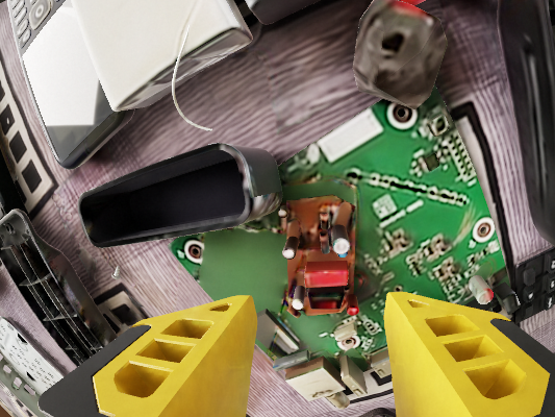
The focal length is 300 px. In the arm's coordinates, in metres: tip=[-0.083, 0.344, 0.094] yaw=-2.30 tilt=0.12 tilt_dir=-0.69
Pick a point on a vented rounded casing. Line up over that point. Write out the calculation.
Vented rounded casing: pixel (3, 334)
Spot straight below the gripper: (318, 279)
Offset right in the image: about -0.310 m
Offset up in the image: about -0.096 m
Image right, in the arm's axes = (cos(yaw), sin(yaw)) = (cos(-2.30), sin(-2.30)) = (-0.666, -0.746)
Image up, in the arm's axes = (-sin(yaw), cos(yaw)) = (0.746, -0.666)
Move = offset right * image right + offset up * image up = -0.310 * (-0.666, -0.746) + (-0.096) * (0.746, -0.666) = (0.135, 0.295) m
Target = tip + move = (-0.083, 0.344) + (0.135, 0.295) = (0.052, 0.639) m
Length of the move = sqrt(0.135^2 + 0.295^2) = 0.324 m
Lined up already (within 0.02 m)? 0.324 >= 0.02, so no
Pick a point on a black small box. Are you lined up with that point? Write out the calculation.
Black small box: pixel (178, 186)
Spot straight below the gripper: (318, 279)
Offset right in the image: about -0.054 m
Offset up in the image: about 0.035 m
Image right, in the arm's axes = (cos(yaw), sin(yaw)) = (cos(-2.30), sin(-2.30)) = (-0.666, -0.746)
Image up, in the arm's axes = (-sin(yaw), cos(yaw)) = (0.746, -0.666)
Move = offset right * image right + offset up * image up = -0.054 * (-0.666, -0.746) + 0.035 * (0.746, -0.666) = (0.062, 0.017) m
Target = tip + move = (-0.083, 0.344) + (0.062, 0.017) = (-0.021, 0.361) m
Length of the move = sqrt(0.062^2 + 0.017^2) = 0.064 m
Lined up (within 0.02 m)? 0.064 >= 0.02, so no
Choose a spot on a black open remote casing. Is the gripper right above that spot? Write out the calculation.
Black open remote casing: pixel (59, 309)
Spot straight below the gripper: (318, 279)
Offset right in the image: about -0.145 m
Offset up in the image: about -0.026 m
Image right, in the arm's axes = (cos(yaw), sin(yaw)) = (cos(-2.30), sin(-2.30)) = (-0.666, -0.746)
Image up, in the arm's axes = (-sin(yaw), cos(yaw)) = (0.746, -0.666)
Move = offset right * image right + offset up * image up = -0.145 * (-0.666, -0.746) + (-0.026) * (0.746, -0.666) = (0.077, 0.125) m
Target = tip + move = (-0.083, 0.344) + (0.077, 0.125) = (-0.006, 0.469) m
Length of the move = sqrt(0.077^2 + 0.125^2) = 0.147 m
Lined up (within 0.02 m)? 0.147 >= 0.02, so no
